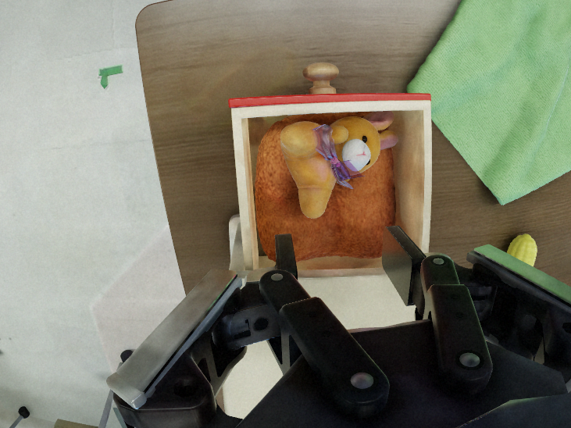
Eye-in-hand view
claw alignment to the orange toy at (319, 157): 0.3 centimetres to the left, 3.3 centimetres up
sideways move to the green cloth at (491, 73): 15.7 centimetres to the right
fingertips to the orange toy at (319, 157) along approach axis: 4.7 centimetres
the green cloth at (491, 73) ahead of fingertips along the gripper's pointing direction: 12.1 centimetres
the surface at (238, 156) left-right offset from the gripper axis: 4.8 centimetres to the left
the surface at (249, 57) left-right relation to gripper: Left
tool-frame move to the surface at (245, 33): 4.8 centimetres to the left, 11.4 centimetres up, 13.1 centimetres forward
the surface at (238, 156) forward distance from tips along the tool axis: 4.0 centimetres
